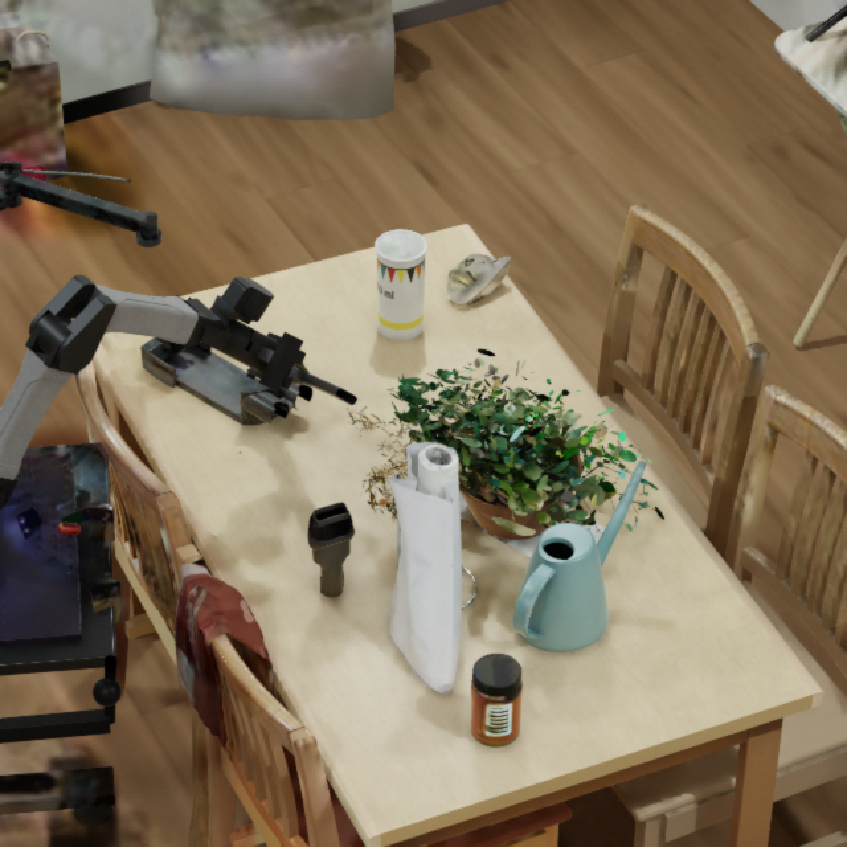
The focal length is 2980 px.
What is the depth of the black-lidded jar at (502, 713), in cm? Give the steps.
Actual span ~ 7.3 cm
Opposite edges: (471, 712), (521, 714)
Span in the image = sqrt((521 - 471)**2 + (714 - 712)**2) = 50 px
Distance = focal length * actual span / span in the image = 2980 * 7.3 / 50 = 435.1 cm
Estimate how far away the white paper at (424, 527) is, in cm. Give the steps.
Actual span ~ 36.3 cm
Opposite edges: (424, 442), (424, 682)
Span in the image = 682 - 442 = 240 px
Distance = focal length * actual span / span in the image = 2980 * 36.3 / 240 = 450.7 cm
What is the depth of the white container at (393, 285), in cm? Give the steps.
Actual span ~ 19.3 cm
Opposite edges: (401, 229), (401, 340)
Span in the image = 340 - 229 = 111 px
Distance = focal length * actual span / span in the image = 2980 * 19.3 / 111 = 518.1 cm
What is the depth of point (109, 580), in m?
4.556
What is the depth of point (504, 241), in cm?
659.9
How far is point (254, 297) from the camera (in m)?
4.666
